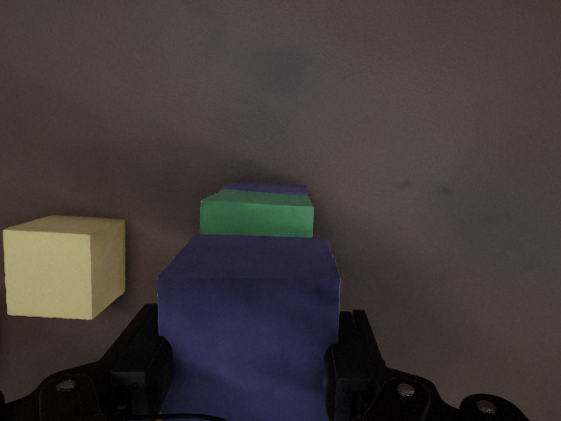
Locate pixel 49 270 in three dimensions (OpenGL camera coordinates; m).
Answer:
(-0.157, -0.041, -0.296)

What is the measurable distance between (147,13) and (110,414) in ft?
0.965

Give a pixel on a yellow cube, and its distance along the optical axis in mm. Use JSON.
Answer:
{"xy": [46, 256], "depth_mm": 295}

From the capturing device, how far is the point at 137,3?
0.325 metres

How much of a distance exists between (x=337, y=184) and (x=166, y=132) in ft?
0.462

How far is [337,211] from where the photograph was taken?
343mm

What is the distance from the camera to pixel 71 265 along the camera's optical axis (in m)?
0.295

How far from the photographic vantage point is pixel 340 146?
0.335 meters

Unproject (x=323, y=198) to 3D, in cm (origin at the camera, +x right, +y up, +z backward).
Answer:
(3.4, 0.9, -34.2)

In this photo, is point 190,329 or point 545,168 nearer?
point 190,329

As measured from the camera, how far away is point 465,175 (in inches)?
13.18

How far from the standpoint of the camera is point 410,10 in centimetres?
31.8

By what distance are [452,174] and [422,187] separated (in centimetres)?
2.5

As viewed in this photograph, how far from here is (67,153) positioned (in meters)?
0.344

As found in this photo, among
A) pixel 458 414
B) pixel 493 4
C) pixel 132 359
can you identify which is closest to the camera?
pixel 458 414

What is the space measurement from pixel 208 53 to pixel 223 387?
0.260 m

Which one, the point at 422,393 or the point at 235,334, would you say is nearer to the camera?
the point at 422,393

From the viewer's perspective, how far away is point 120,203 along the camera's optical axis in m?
0.348
